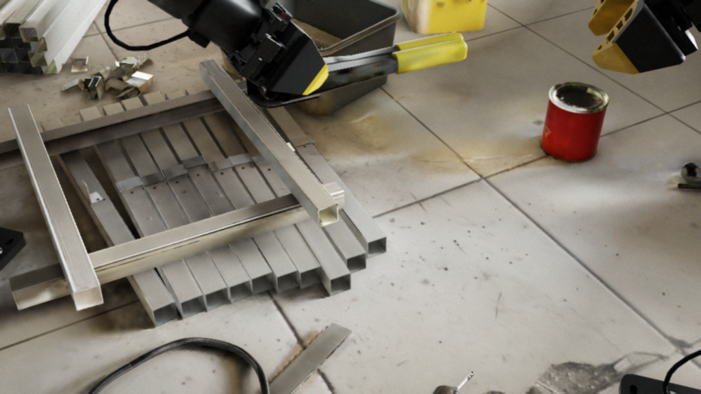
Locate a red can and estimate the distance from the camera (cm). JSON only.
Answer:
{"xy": [582, 140], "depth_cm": 91.8}

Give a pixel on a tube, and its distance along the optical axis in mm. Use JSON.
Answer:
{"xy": [179, 111], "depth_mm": 959}

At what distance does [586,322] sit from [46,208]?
0.538 meters

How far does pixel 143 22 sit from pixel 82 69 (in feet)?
0.553

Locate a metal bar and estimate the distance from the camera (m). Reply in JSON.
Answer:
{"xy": [70, 161], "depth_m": 0.903}

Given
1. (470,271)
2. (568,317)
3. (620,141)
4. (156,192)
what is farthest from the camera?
(620,141)

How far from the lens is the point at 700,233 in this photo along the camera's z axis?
32.87 inches

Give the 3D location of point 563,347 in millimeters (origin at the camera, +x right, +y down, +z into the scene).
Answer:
(196, 139, 709)

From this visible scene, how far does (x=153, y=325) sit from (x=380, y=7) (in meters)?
0.554

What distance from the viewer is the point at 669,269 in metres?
0.791

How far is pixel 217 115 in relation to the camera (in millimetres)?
981

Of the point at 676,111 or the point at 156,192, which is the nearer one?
the point at 156,192

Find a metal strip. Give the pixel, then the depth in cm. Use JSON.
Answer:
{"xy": [334, 339], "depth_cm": 71.2}

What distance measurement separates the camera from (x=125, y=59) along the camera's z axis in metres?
1.125

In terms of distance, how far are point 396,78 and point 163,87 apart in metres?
0.332

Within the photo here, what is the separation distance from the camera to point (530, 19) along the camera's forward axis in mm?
1258

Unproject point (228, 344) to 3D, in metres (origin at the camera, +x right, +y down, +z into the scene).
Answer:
(-0.111, 0.135, 0.702)

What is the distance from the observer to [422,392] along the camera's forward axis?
668mm

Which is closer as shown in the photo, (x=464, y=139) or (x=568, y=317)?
(x=568, y=317)

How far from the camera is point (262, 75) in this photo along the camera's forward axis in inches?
27.39

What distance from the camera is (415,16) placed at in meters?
1.199
